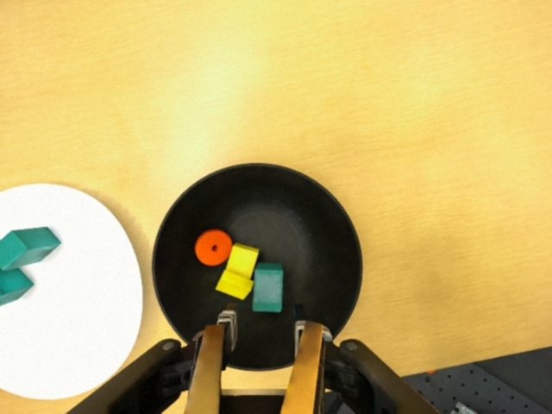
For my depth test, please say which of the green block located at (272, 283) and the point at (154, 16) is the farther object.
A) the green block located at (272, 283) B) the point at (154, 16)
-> B)
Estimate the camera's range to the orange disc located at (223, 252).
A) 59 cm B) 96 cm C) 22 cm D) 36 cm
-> C)
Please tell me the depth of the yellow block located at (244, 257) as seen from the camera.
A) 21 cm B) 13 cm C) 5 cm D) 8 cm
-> A)
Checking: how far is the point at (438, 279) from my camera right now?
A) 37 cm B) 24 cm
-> B)
